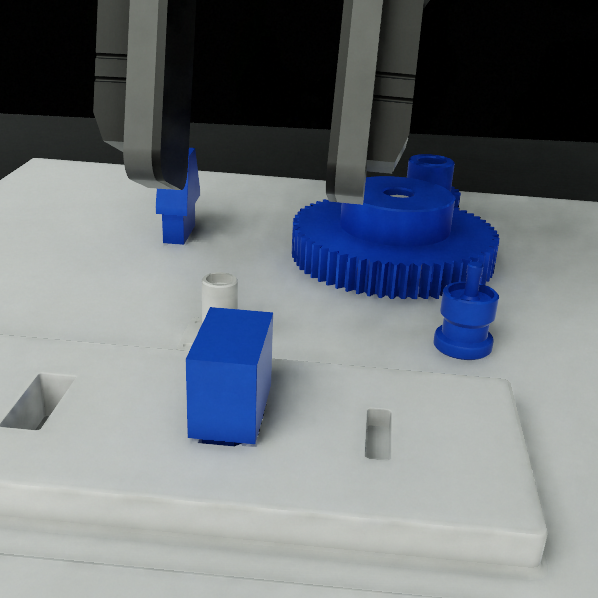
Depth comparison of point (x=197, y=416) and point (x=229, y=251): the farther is point (x=229, y=251).
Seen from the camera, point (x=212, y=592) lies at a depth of 0.11 m.
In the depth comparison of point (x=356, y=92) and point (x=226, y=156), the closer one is point (x=356, y=92).
